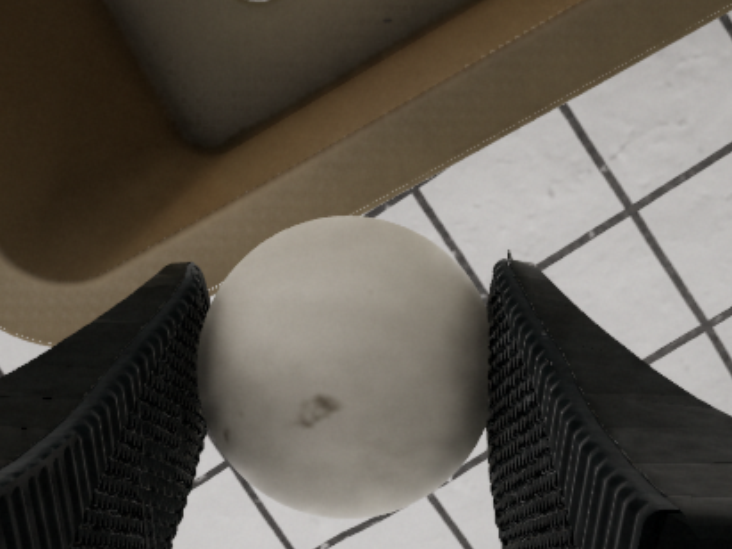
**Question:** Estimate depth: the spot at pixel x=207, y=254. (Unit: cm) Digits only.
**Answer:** 17.7

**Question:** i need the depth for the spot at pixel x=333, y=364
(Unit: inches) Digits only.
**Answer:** 3.9

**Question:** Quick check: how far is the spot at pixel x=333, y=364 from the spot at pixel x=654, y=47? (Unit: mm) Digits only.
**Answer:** 93

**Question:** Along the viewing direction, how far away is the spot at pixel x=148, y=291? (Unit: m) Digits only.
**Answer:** 0.112

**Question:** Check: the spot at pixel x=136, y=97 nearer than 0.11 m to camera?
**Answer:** no

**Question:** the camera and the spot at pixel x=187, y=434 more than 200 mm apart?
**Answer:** no

